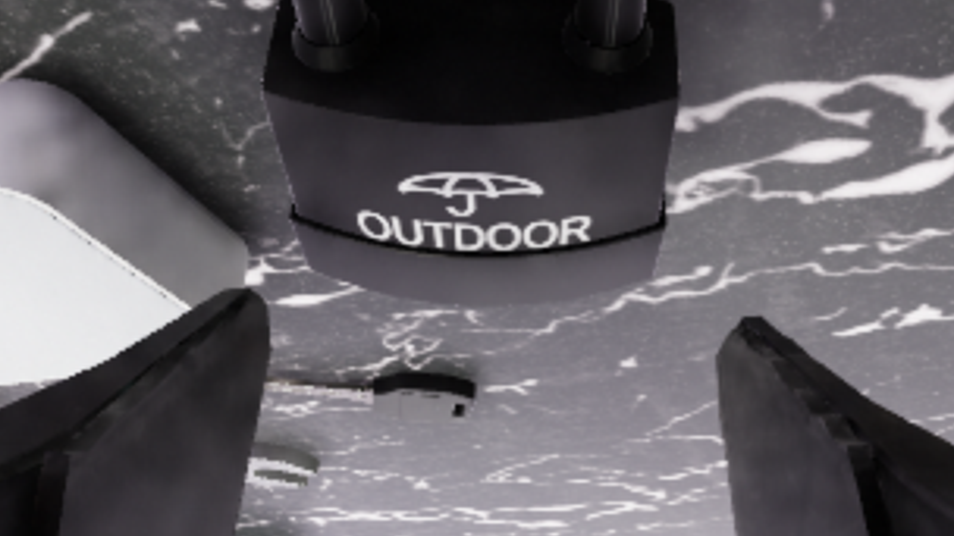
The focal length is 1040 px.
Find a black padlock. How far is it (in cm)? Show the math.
Location: (491, 139)
Edge pixels: (273, 32), (677, 32)
Span in the image = 677 - 273 = 404 px
Physical span ~ 5.2 cm
Distance = focal length * physical span / span in the image = 1040 * 5.2 / 404 = 13.4 cm
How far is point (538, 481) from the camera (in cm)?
35.7
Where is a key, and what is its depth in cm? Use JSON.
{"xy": [444, 405], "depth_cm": 27.2}
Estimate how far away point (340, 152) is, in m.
0.131
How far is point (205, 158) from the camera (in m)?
0.179
